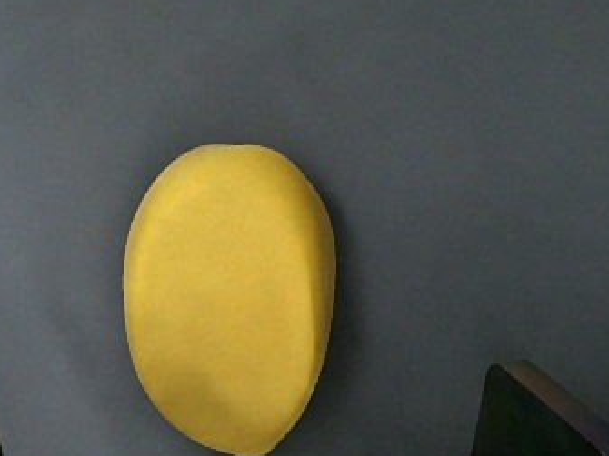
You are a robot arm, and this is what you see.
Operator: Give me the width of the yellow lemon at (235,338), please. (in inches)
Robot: 2.0 inches
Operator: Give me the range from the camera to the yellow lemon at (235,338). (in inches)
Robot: 4.4 inches
